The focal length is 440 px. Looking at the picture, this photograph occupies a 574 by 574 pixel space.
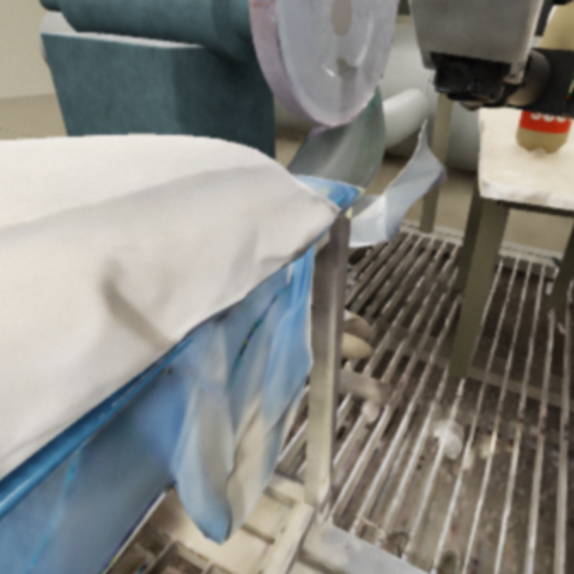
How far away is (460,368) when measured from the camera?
0.701m

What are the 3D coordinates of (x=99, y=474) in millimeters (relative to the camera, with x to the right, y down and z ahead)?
(-65, 68, 179)

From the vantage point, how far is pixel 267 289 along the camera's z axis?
261 mm

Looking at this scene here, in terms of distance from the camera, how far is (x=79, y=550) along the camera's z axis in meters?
0.182

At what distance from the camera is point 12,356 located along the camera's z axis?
0.531 feet

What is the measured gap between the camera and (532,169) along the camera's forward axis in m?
0.471

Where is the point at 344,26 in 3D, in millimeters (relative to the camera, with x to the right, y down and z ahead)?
(103, -421, 666)

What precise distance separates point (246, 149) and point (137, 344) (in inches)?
5.11

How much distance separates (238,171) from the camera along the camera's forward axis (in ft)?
0.753

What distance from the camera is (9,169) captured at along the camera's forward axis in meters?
0.234

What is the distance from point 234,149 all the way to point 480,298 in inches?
19.82

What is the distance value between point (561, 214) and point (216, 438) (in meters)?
0.424

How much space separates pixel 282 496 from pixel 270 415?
26.1cm

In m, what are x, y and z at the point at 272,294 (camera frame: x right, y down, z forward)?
(-0.003, 0.002, 0.270)

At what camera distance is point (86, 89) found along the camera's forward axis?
947 millimetres

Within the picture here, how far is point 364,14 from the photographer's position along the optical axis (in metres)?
0.695
